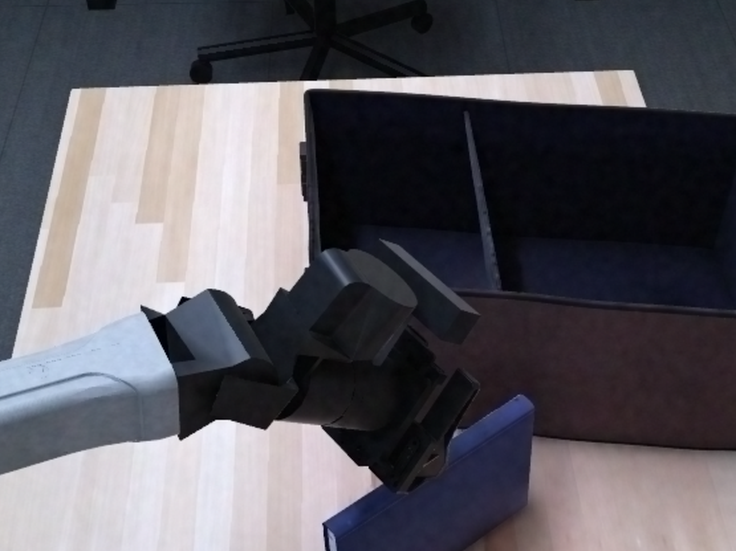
The distance between the camera and the blue book near [478, 480] comes out to 3.4 ft.
Straight-line distance, the blue book near [478, 480] to pixel [184, 519]: 0.9 ft.
The distance between the camera and pixel [184, 519] comes out to 3.7 ft.
The distance from the camera to pixel [135, 141] is 5.0 ft.
The camera is separated from pixel [714, 268] by 4.4 ft.
The camera sees pixel [451, 209] at a depth of 4.4 ft.
In this image, the depth of pixel [150, 142] is roughly 5.0 ft.
